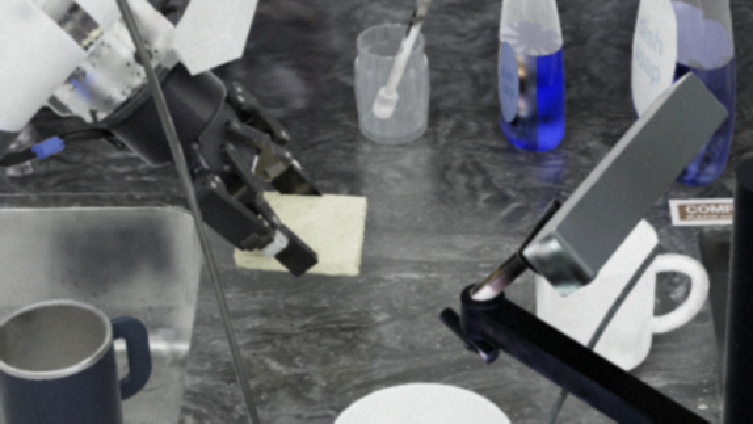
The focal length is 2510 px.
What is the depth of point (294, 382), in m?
1.69
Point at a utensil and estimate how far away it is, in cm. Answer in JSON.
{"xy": [403, 50], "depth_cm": 189.3}
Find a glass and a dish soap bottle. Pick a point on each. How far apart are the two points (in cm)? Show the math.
Glass: at (388, 93), depth ≈ 190.5 cm
Dish soap bottle: at (533, 22), depth ≈ 186.3 cm
Offset across the image ≈ 11.9 cm
Depth offset = 190.5 - 186.3 = 4.2 cm
Distance = √(offset across the image² + depth offset²) = √(11.9² + 4.2²) = 12.6 cm
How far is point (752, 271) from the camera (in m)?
1.01
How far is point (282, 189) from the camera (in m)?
1.77
